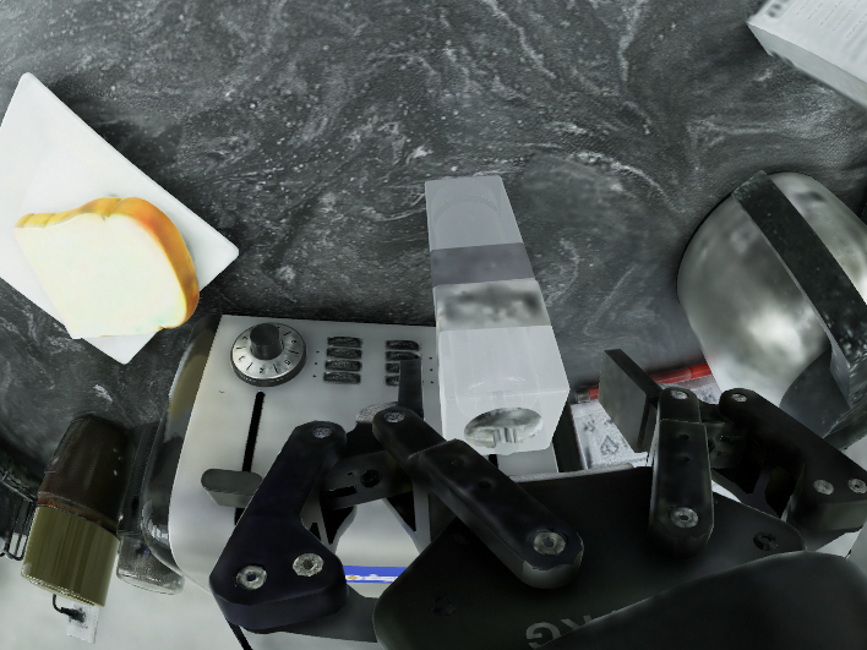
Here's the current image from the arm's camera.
Input: which one closer to gripper, the white square plate at pixel (x=71, y=158) or the translucent rectangular container?
Output: translucent rectangular container
Input: Camera view: the point at (x=737, y=216) left or right of the gripper?
Output: right
Input: The bread slice is the target. How far do I shift sideways and vertically to align in cm? Digits only. Positive means left and up.
Output: (24.9, 2.5)
Input: Could you work out how far sideways the hand has to go to line up with the point at (x=708, y=370) in cm? Digits only. Positive means left.
Output: -25.0
Input: Tell the distance of the fingers tips to the point at (x=396, y=175). Measure in cm. Digits only.
Output: 14.5
